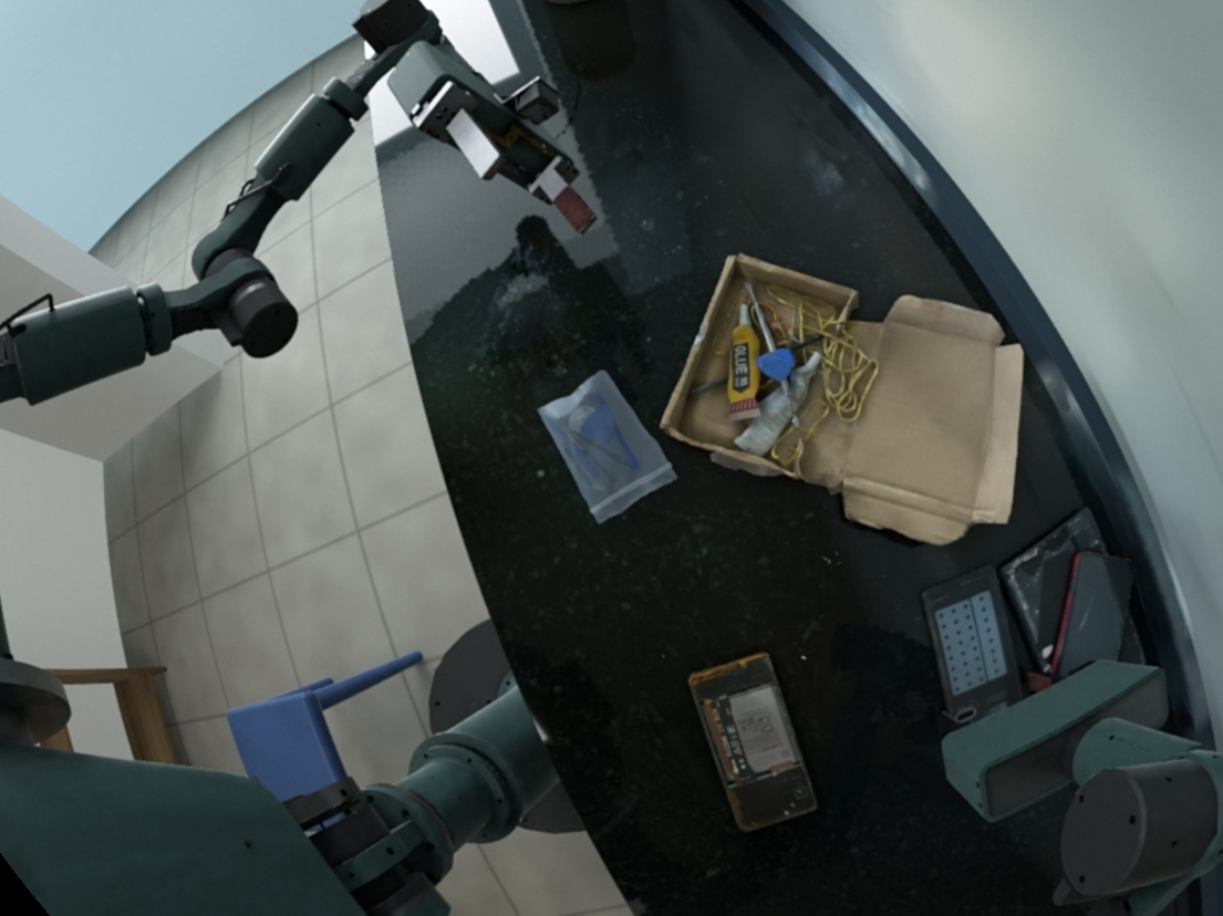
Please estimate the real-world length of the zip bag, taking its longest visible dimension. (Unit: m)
0.113

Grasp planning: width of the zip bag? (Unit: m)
0.075

